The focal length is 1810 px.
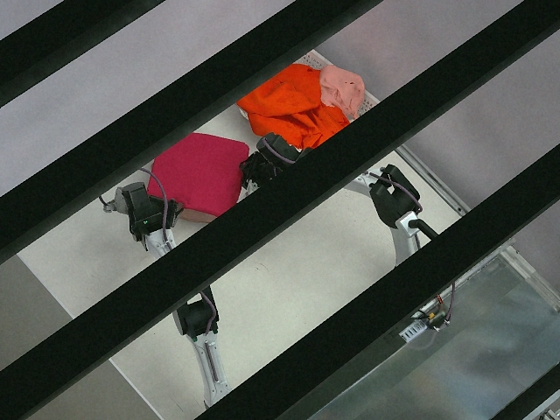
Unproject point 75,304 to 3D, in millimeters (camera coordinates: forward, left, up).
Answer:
(4467, 505, -235)

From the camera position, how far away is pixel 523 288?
4552 millimetres

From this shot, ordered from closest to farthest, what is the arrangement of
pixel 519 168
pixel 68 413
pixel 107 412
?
pixel 107 412
pixel 68 413
pixel 519 168

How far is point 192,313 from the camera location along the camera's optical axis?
4.083 meters

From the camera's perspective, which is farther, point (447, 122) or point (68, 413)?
point (447, 122)

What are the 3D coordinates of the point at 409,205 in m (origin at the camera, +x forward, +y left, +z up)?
(4.208, -0.303, 0.011)

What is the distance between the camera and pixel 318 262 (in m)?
4.559

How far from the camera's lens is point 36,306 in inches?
141.28

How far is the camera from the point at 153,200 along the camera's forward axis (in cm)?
436.6

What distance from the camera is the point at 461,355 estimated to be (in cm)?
444.9

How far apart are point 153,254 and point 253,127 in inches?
23.73

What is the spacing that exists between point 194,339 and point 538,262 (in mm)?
996

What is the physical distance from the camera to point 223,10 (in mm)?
4552

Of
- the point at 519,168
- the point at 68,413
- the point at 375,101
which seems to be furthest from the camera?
the point at 375,101

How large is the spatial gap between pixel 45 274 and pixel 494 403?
1.156 m

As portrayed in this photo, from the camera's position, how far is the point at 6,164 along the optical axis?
14.282 feet

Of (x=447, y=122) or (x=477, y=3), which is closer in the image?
(x=477, y=3)

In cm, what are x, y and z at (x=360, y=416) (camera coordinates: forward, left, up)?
(435.6, -19.3, -49.7)

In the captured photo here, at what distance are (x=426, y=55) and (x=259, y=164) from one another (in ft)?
1.611

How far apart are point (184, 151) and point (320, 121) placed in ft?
1.227

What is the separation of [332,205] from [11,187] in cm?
81.9

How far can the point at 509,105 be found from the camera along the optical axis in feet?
13.968

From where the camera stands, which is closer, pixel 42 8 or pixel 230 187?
pixel 42 8
